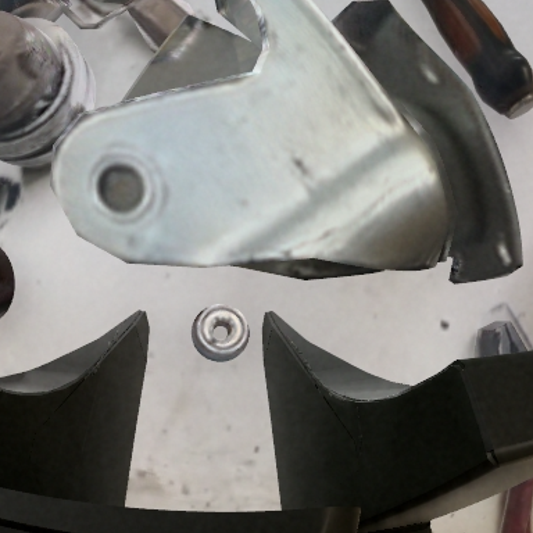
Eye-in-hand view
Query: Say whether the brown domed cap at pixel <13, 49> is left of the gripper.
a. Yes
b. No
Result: a. Yes
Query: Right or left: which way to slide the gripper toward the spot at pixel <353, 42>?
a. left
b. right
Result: b. right
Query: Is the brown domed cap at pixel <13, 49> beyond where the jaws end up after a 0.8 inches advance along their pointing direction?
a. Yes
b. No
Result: a. Yes
